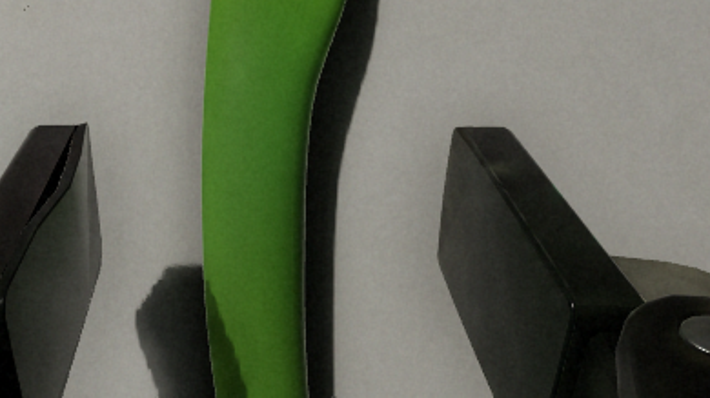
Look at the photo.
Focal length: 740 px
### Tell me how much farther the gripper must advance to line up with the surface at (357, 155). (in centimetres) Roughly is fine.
About 2 centimetres

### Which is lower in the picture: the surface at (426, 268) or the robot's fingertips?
The surface at (426, 268)

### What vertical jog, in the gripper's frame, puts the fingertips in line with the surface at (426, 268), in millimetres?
Down: 21 millimetres

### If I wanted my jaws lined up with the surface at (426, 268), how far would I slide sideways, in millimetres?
Right: 25 millimetres

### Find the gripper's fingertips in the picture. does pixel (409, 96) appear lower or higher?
Higher

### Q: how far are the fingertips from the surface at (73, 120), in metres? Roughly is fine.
About 0.04 metres

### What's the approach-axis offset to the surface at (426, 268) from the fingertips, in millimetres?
About 8 millimetres

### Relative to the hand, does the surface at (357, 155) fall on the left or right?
Right

